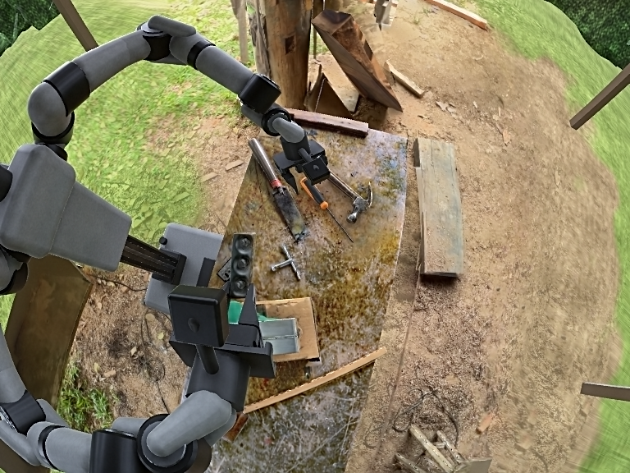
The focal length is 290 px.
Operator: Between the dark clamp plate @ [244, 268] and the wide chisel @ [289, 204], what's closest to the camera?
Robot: the dark clamp plate
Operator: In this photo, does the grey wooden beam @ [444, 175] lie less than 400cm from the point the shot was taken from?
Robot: yes
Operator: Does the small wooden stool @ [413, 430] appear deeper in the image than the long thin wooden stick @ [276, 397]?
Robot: yes
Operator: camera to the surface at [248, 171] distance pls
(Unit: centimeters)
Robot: 85.2cm
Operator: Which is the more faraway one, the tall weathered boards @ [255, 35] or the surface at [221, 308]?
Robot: the tall weathered boards @ [255, 35]
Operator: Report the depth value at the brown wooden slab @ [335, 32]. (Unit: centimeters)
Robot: 95.9cm
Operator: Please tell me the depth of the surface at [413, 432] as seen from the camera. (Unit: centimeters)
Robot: 126.3cm
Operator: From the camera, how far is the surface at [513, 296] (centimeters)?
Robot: 153.1cm
